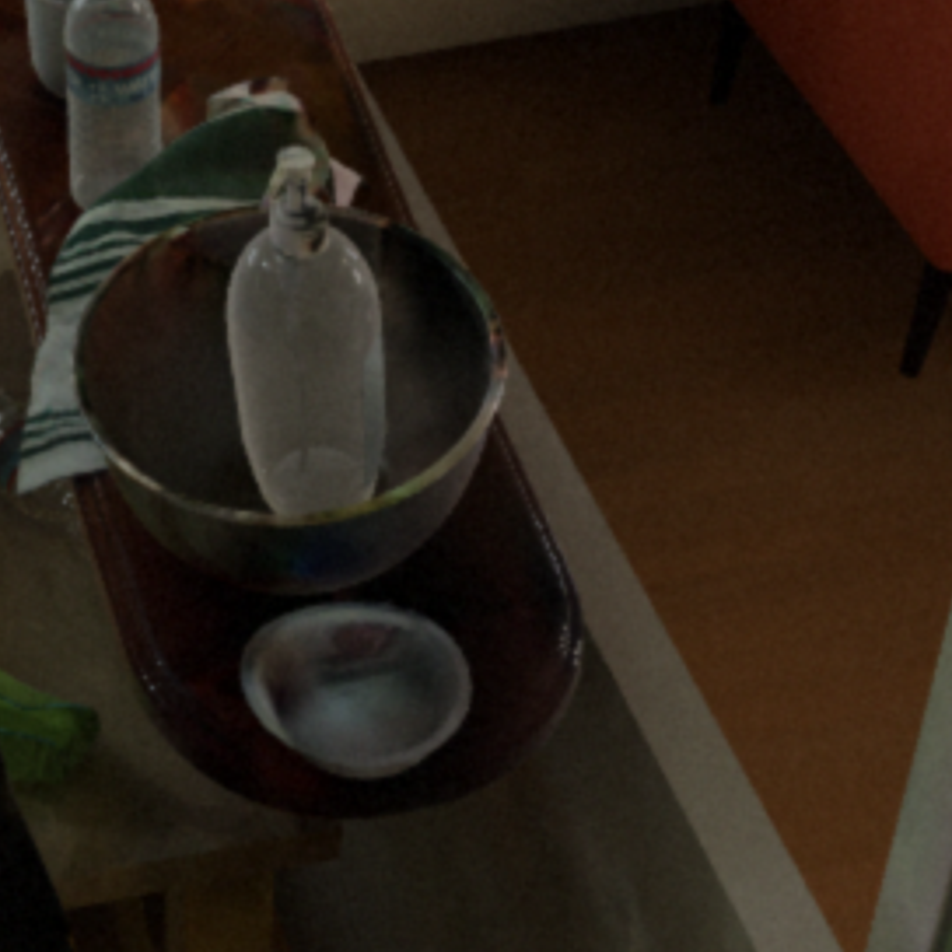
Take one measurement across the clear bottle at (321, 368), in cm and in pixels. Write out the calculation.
True size ≈ 8.8 cm
Edges: (234, 374), (384, 364)
Size in the image = sqrt((384 - 234)^2 + (374 - 364)^2) = 150 px
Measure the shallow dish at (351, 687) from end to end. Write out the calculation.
True size ≈ 12.6 cm
Edges: (245, 689), (469, 689)
Size in the image = 469 - 245 = 224 px
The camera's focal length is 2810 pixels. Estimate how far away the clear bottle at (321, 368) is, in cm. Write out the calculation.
Distance = focal length * true size / size in the image = 2810 * 8.8 / 150 = 164.9 cm
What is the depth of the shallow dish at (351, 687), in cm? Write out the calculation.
Distance = focal length * true size / size in the image = 2810 * 12.6 / 224 = 158.1 cm
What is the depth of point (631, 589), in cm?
174.7
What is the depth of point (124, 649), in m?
1.672
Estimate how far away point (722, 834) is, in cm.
160.0
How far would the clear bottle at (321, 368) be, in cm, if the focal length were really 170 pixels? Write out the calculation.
Distance = focal length * true size / size in the image = 170 * 8.8 / 150 = 10.0 cm
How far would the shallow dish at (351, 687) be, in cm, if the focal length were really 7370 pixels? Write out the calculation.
Distance = focal length * true size / size in the image = 7370 * 12.6 / 224 = 414.6 cm
